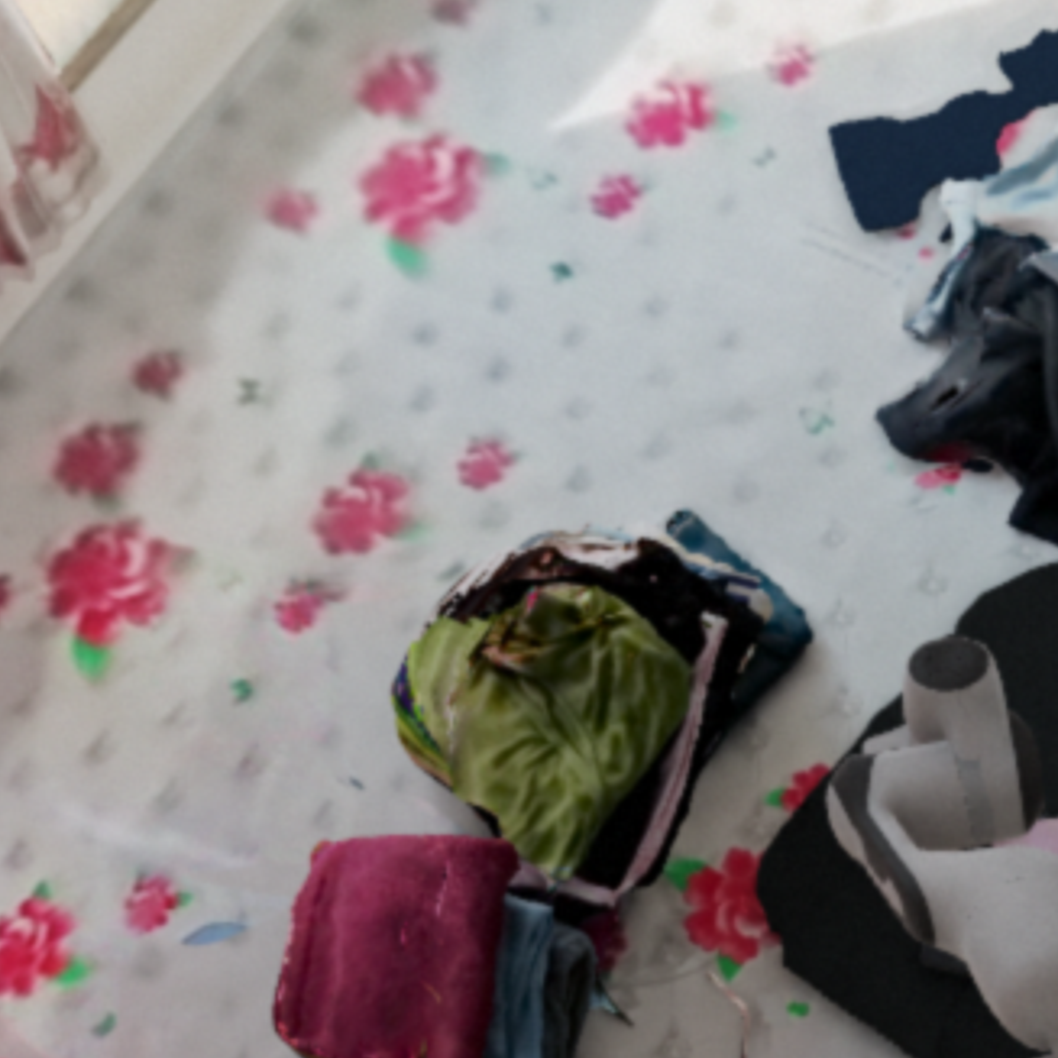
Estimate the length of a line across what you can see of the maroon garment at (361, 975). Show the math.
True span ≈ 22.9 cm
Edges: (281, 959), (494, 1003)
Span in pixels = sqrt((494 - 281)^2 + (1003 - 959)^2) = 217 px
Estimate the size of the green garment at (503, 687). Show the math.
True span ≈ 30.4 cm
Edges: (411, 650), (662, 751)
Span in pixels = sqrt((662 - 411)^2 + (751 - 650)^2) = 271 px
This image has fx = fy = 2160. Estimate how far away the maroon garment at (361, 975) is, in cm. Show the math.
Depth = focal length * true span / span in pixels = 2160 * 22.9 / 217 = 227.9 cm
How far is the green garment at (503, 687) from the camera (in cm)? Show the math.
Depth = focal length * true span / span in pixels = 2160 * 30.4 / 271 = 242.3 cm
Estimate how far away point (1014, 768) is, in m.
1.858
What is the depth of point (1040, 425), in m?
2.449
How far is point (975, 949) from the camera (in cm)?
163.6
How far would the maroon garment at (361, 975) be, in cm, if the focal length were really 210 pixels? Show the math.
Depth = focal length * true span / span in pixels = 210 * 22.9 / 217 = 22.2 cm
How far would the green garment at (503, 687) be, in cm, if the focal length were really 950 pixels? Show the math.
Depth = focal length * true span / span in pixels = 950 * 30.4 / 271 = 106.6 cm
